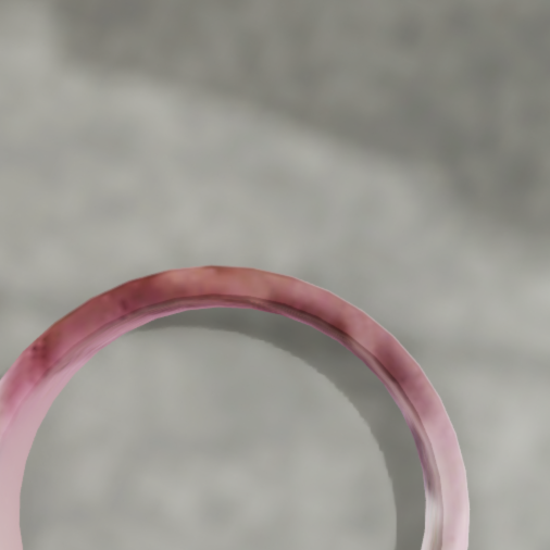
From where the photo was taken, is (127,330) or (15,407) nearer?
(15,407)

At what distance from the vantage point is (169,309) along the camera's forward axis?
7.26 inches

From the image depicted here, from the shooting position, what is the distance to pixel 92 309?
0.560 feet

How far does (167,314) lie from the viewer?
195 millimetres

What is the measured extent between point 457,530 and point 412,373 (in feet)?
0.088

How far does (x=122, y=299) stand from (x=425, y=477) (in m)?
0.063

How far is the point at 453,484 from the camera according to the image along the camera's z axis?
7.11 inches

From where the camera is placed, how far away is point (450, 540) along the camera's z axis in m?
0.180

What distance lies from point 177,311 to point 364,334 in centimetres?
3.5

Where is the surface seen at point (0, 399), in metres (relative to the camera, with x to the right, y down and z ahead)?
(-0.041, 0.019, 0.168)

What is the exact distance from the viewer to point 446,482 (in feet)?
0.591

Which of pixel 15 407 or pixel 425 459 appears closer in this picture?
pixel 15 407

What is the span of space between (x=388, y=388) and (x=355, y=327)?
0.069 ft

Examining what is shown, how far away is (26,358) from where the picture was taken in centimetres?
16.9

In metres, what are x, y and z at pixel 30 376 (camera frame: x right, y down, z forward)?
(-0.037, 0.015, 0.169)

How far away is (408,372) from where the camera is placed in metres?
0.180

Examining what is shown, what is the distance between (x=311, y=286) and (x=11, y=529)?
6.4 centimetres

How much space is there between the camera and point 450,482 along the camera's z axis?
18.0cm

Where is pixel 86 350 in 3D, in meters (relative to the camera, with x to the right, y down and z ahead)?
(-0.030, 0.012, 0.182)
